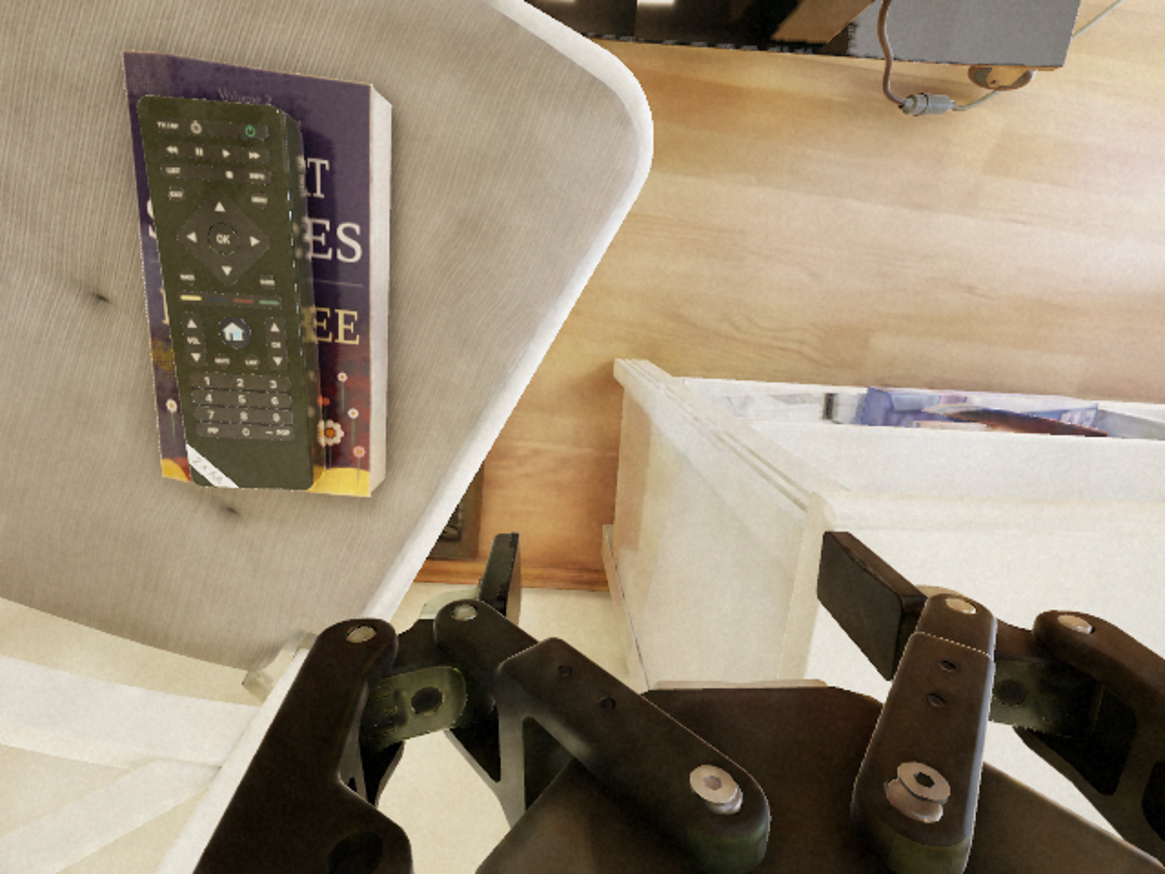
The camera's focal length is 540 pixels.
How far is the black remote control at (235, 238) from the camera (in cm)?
22.0
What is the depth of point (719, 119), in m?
0.72
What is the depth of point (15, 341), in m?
0.28
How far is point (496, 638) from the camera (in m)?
0.10
